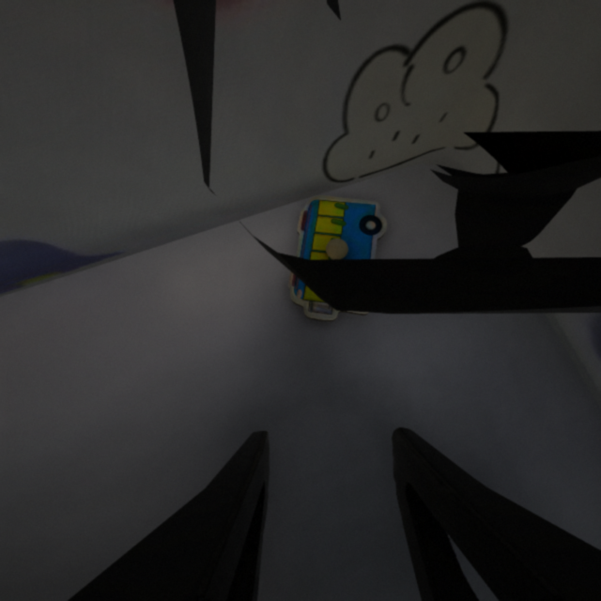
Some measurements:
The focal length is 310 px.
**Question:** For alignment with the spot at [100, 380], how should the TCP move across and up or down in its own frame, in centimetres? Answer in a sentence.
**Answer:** To line the gripper up with the spot at [100, 380] in its own frame, it should move 12.1 centimeters left and 2.1 centimeters down.

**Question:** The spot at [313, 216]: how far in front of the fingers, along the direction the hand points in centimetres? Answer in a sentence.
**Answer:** For the fingertips to be even with the spot at [313, 216], the arm must advance 12.4 centimeters.

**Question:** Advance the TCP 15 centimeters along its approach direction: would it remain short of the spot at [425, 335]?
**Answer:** no

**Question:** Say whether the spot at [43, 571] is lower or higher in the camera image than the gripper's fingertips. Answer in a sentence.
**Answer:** The spot at [43, 571] is lower in the camera image.

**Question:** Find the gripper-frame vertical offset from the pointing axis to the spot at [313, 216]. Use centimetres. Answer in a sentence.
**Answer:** On the wrist cam picture, the spot at [313, 216] is away from where the fingers aim, vertically, by 6.4 centimeters up.

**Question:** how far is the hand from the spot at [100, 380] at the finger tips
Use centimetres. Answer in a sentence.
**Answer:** The spot at [100, 380] is located 14.1 centimeters from the end effector's fingertips.

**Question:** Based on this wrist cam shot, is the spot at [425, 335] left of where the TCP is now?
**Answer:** no

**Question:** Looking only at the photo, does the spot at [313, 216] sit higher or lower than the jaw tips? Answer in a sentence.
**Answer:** In the photo, the spot at [313, 216] appears higher than the jaw tips.

